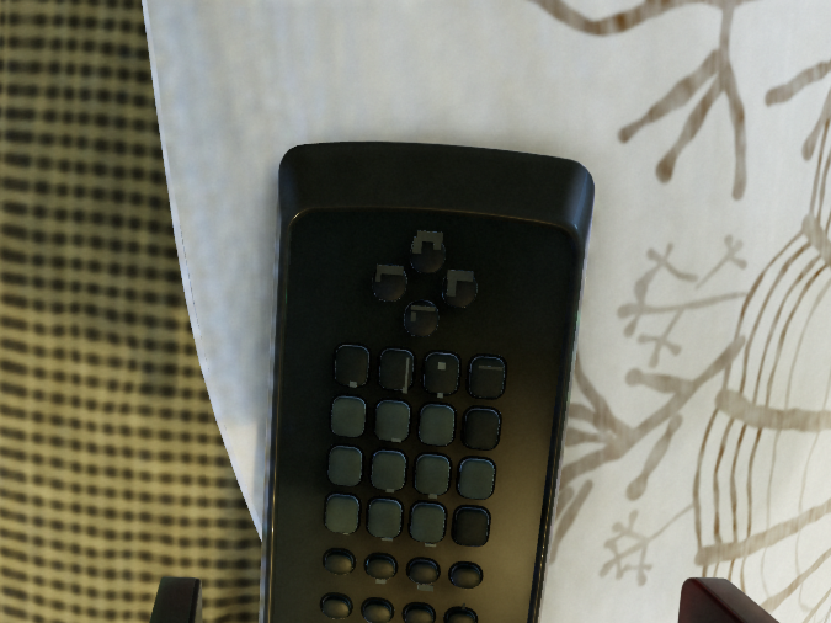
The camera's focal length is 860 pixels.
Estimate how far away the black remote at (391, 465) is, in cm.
14.8
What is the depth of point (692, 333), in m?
0.168
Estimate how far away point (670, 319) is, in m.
0.165
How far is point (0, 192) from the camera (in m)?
0.213
